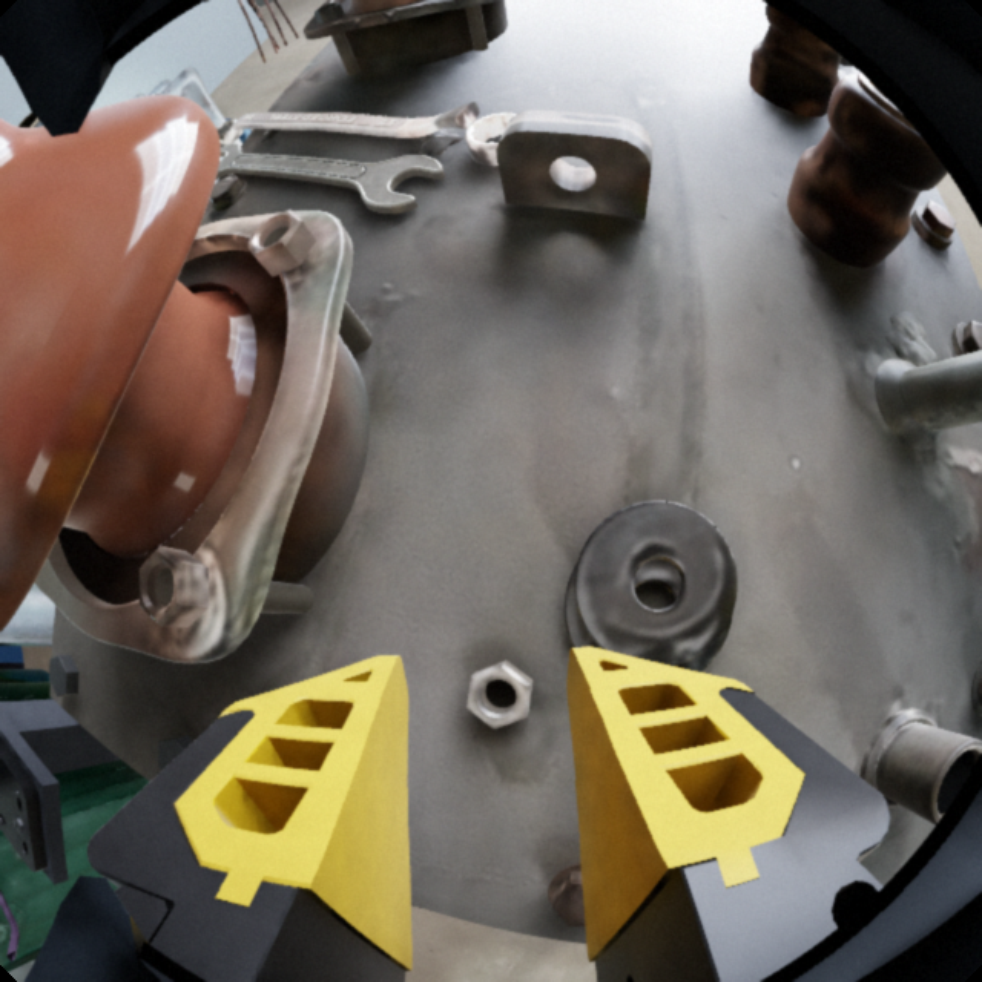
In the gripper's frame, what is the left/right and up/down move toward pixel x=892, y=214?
Right 0.140 meters / up 0.117 meters

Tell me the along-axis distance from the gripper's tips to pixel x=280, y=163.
Around 0.171 meters

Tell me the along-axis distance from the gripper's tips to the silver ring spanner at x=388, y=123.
Around 0.164 meters

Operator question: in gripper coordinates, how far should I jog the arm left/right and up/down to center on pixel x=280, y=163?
Left 0.102 meters / up 0.147 meters

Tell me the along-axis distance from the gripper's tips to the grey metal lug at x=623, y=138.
Around 0.078 meters

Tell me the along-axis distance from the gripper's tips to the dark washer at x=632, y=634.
Around 0.015 meters

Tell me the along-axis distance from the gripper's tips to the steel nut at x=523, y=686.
Around 0.009 meters

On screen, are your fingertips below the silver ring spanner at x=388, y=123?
Yes

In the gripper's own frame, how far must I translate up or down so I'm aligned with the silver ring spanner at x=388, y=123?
Up 0.159 meters

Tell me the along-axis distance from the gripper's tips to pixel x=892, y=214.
Around 0.056 meters

